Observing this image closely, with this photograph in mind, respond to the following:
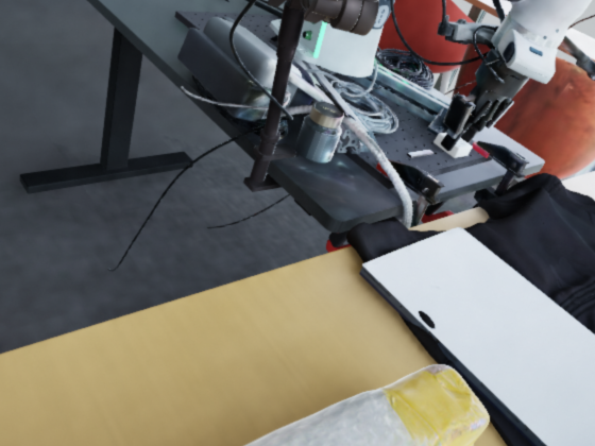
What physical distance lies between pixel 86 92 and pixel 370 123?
68.20 inches

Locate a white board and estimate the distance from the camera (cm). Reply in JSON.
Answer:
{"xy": [472, 288], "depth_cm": 64.2}

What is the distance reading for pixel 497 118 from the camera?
0.934 m

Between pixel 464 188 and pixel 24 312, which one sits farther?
pixel 24 312

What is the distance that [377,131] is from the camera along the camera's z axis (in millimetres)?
897

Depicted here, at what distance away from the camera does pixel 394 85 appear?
1052mm

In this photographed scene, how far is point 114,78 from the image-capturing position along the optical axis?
64.27 inches

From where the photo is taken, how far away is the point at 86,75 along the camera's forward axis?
2.382 m

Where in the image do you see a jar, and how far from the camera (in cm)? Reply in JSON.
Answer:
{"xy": [321, 150], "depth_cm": 79.4}

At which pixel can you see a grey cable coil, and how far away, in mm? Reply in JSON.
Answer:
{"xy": [385, 124], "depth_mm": 917}

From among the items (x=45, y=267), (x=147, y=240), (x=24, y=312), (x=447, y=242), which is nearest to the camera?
(x=447, y=242)

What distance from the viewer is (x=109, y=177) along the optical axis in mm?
1813

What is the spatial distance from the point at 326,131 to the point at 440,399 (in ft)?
1.498

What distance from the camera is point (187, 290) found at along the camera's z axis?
1566 mm

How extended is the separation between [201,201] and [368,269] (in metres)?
1.372

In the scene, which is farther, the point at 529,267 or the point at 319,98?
the point at 319,98

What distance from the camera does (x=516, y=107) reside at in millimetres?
1816

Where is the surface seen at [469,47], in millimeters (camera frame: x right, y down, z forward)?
(602, -617, 1936)

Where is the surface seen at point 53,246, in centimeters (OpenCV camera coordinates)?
(-68.3, 6.7, 154.4)

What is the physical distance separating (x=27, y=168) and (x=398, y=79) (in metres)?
1.287
